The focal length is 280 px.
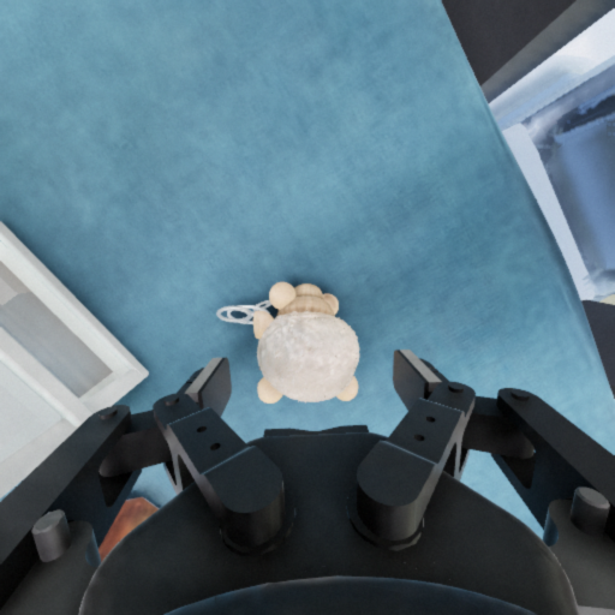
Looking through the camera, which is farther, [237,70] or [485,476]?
[485,476]

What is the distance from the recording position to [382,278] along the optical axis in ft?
0.658

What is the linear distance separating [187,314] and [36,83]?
16.7 centimetres

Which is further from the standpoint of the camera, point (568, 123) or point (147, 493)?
point (568, 123)

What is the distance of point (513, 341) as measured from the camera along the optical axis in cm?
21.3

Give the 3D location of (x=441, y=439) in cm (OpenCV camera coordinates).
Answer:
(3.2, 3.2, 6.7)

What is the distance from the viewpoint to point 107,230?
190mm

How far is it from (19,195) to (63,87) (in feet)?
0.246

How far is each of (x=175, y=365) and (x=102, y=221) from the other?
4.46 inches

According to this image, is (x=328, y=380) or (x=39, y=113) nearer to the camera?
(x=328, y=380)

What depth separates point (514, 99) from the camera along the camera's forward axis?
488mm

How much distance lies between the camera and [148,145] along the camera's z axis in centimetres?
17.9

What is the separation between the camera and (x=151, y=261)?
0.641 feet

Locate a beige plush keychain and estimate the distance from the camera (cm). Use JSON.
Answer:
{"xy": [308, 360], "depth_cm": 14.4}

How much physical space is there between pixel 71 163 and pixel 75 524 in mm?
212

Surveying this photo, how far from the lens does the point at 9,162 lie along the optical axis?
180 mm

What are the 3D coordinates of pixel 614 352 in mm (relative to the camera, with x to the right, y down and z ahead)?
(392, 58, 353)

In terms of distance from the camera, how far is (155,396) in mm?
218
